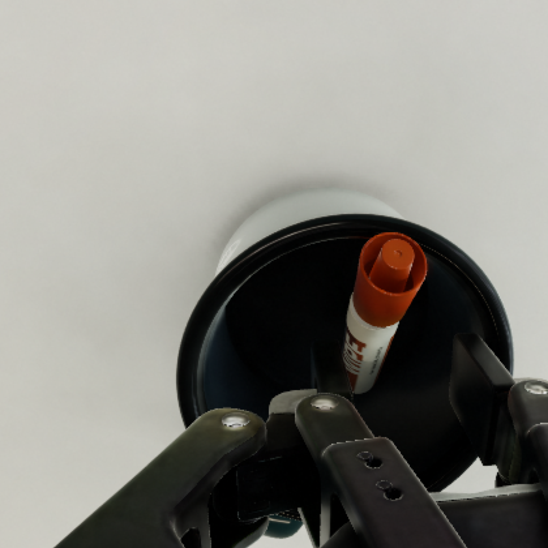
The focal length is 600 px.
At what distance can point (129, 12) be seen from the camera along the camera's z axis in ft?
0.773

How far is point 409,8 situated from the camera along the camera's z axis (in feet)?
0.776

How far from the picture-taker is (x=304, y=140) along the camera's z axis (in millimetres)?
252

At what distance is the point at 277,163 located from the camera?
0.254m

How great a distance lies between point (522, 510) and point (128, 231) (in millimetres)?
213

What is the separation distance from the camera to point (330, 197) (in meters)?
0.222

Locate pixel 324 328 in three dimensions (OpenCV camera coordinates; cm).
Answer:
(2.2, 2.4, 26.2)

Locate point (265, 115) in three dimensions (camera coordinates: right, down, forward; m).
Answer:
(-0.003, -0.067, 0.249)

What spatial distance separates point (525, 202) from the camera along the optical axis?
26.0 centimetres

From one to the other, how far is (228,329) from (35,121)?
0.126 m

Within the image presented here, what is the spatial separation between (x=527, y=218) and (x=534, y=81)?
0.063 metres

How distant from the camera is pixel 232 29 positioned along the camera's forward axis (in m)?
0.239

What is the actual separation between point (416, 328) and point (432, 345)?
1.9 centimetres

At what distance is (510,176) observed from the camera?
10.10 inches

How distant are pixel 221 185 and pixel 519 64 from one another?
144 millimetres

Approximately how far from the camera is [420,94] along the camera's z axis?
247 millimetres

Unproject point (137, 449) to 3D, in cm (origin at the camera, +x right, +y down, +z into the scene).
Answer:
(-6.8, 8.9, 29.2)
